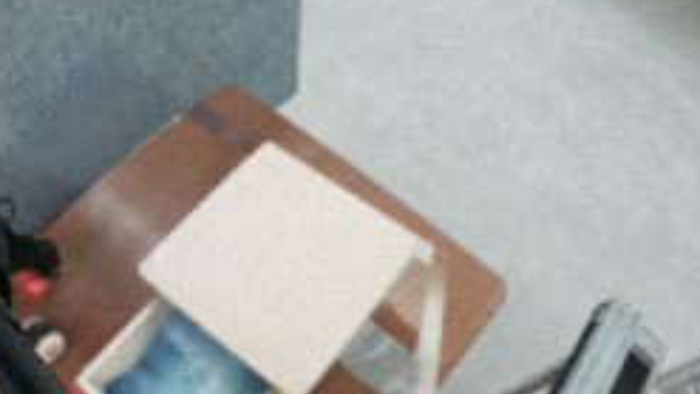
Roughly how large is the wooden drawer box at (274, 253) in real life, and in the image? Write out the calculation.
Physical span ≈ 15.6 cm
Opposite edges: (207, 195), (359, 328)
Apparent span = √((359 - 207)² + (328 - 195)²) = 202 px
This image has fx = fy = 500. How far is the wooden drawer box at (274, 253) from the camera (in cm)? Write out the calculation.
Distance = focal length · physical span / apparent span = 500 · 15.6 / 202 = 38.6 cm
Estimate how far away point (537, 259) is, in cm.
124.6
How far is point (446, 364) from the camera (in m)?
0.431
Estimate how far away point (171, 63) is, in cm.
50.7
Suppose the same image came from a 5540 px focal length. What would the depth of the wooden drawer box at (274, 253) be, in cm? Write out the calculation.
Distance = focal length · physical span / apparent span = 5540 · 15.6 / 202 = 427.8 cm
